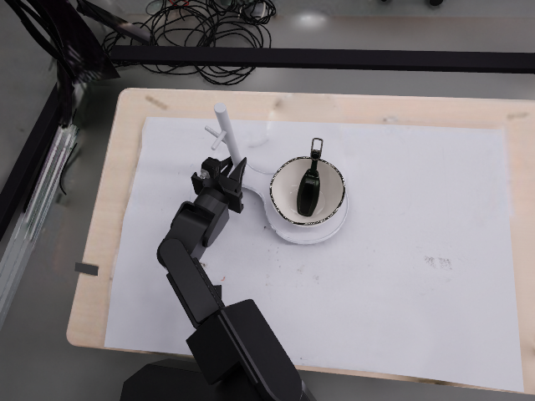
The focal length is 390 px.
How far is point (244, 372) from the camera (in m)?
0.557
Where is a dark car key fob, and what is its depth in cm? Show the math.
Pixel: (306, 193)
Edges: (303, 216), (319, 137)
Apparent span = sqrt((319 - 303)**2 + (216 - 137)**2) = 81 px
Physical span ~ 15.6 cm
Depth = focal length * physical span / apparent span = 390 * 15.6 / 81 = 75.1 cm
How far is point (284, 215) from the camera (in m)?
0.728
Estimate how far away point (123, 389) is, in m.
1.210
